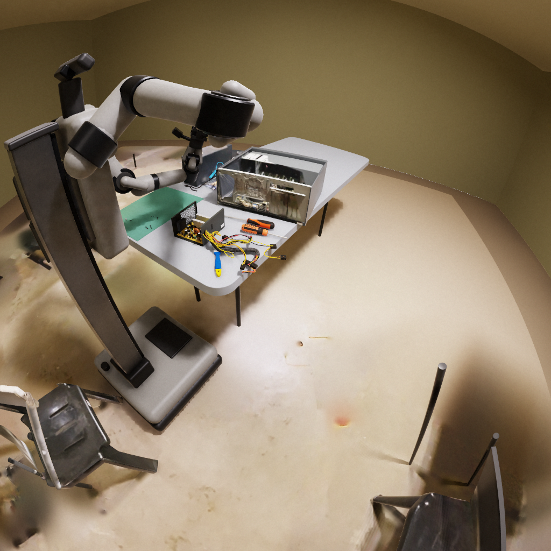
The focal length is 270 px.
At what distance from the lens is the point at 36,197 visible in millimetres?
426

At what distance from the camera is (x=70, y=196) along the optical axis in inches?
20.27

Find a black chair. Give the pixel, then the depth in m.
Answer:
(64,460), 0.563 m

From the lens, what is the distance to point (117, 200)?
0.617m

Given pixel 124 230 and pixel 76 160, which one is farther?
pixel 124 230

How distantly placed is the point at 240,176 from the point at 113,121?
2.182 feet

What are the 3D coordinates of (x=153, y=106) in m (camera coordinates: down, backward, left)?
(-0.296, -0.377, 0.213)

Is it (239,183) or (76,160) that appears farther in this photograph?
(239,183)

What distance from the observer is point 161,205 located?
3.756 feet

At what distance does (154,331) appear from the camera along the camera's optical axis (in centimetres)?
122.0

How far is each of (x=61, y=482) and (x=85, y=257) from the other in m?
0.764

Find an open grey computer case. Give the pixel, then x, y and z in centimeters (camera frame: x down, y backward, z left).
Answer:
(257, 180), at (-37.7, -103.0, 7.2)

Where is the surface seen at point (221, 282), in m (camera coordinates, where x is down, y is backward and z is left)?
(0.021, -0.831, 0.168)

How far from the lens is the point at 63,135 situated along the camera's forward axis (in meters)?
0.444

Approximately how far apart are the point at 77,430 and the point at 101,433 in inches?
4.09

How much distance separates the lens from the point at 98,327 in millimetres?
745

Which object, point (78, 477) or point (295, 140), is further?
point (295, 140)

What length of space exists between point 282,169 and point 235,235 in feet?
1.483

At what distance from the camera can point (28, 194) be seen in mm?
404
